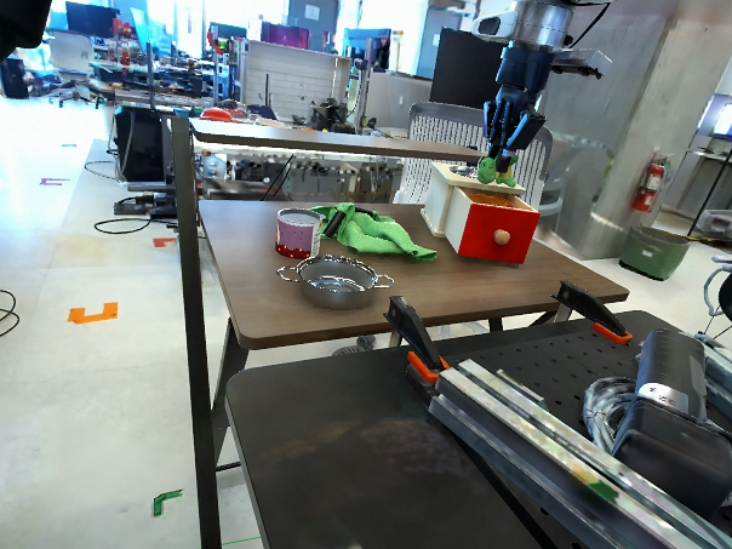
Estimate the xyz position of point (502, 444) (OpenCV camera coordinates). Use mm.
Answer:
(99, 123, 309)

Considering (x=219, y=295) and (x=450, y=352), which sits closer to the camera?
(x=450, y=352)

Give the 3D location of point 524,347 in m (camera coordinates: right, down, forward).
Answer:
(0.171, 0.079, 0.462)

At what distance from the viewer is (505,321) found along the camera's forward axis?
205.3 centimetres

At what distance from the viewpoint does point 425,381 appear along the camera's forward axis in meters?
0.382

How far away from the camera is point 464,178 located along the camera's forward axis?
771 mm

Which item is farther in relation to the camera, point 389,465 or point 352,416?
point 352,416

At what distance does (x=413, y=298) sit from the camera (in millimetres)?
560

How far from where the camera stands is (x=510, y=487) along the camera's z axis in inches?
11.46

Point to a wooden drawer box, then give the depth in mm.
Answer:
(496, 229), 683 mm

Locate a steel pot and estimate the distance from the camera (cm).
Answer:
(322, 273), 57.0 cm

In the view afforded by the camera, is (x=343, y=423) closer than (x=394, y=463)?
No

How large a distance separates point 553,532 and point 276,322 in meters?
0.308

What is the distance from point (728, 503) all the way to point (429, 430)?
8.35 inches

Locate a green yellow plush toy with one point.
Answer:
(484, 171)

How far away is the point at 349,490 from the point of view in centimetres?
28.3

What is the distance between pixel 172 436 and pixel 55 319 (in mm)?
741

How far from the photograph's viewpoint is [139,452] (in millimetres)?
1093

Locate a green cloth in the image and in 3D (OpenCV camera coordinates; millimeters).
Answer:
(348, 229), at (-29, -73, 692)

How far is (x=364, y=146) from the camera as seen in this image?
81.8cm

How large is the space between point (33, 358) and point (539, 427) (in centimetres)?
155.9
